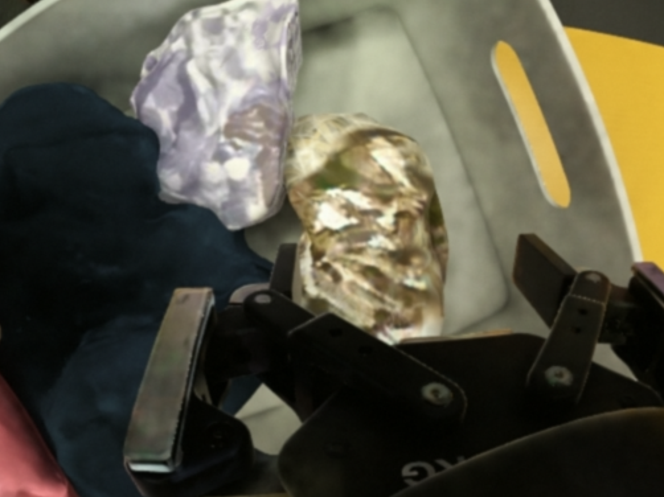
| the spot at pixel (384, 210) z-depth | 230 millimetres |
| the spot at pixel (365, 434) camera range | 74 millimetres |
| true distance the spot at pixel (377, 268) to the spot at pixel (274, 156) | 81 millimetres |
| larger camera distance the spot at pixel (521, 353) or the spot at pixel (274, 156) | the spot at pixel (274, 156) |
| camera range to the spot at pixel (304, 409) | 104 millimetres |
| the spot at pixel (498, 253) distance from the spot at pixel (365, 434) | 277 millimetres |
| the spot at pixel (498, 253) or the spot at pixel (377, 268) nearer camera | the spot at pixel (377, 268) |
